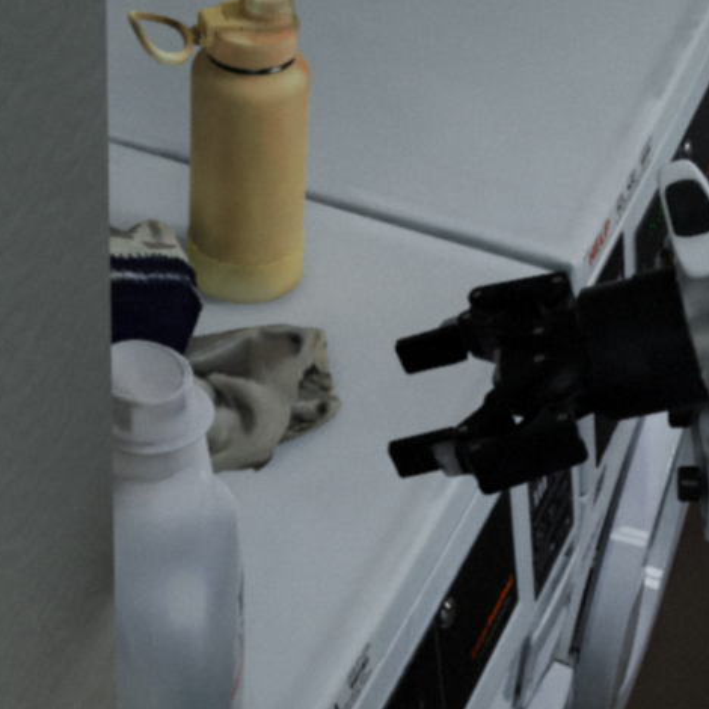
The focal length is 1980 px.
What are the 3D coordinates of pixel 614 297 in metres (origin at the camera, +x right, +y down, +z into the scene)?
(0.136, -0.030, 1.035)

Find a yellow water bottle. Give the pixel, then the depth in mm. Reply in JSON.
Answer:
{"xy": [236, 205], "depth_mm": 1522}

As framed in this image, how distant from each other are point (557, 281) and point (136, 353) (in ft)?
0.780

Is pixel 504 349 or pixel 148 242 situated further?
pixel 148 242

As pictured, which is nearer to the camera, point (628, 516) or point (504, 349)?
point (504, 349)

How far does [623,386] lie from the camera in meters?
1.028

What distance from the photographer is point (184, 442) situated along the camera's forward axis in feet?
3.455

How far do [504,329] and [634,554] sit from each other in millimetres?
950

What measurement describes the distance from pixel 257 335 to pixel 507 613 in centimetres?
32.6

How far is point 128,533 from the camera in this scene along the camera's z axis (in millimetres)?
1069

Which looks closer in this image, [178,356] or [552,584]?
[178,356]

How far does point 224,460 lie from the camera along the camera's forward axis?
1.432 meters

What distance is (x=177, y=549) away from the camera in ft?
3.533

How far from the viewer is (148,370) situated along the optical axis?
3.470 feet

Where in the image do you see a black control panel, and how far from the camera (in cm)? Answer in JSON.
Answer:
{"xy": [457, 669], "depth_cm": 150.6}

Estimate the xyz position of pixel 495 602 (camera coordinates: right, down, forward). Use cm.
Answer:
(11.2, 19.6, 157.0)

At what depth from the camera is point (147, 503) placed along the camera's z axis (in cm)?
107.0

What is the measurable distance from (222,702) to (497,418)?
0.238m

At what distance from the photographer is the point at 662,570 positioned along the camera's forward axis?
2.419m
